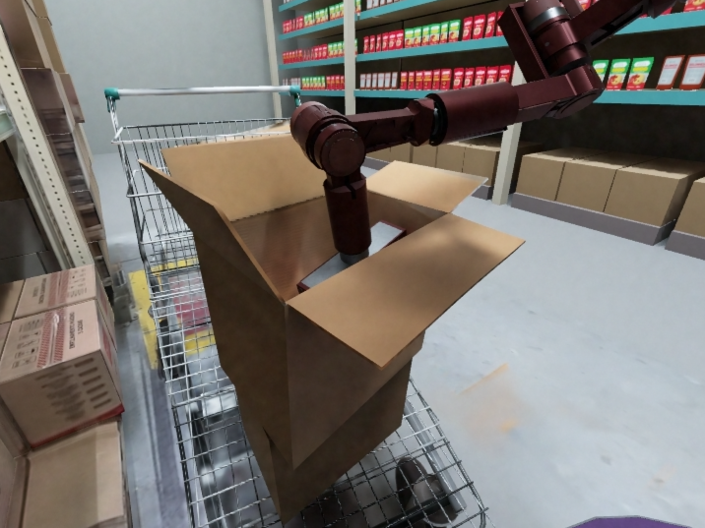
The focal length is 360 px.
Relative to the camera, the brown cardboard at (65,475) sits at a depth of 0.839 metres.
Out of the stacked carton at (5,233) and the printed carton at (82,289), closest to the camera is the printed carton.
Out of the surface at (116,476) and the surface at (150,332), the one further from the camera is the surface at (150,332).
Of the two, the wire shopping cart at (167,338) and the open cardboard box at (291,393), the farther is the wire shopping cart.
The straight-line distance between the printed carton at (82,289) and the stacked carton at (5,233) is 0.530 metres.
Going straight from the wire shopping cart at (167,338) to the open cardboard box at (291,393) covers 1.034 metres.
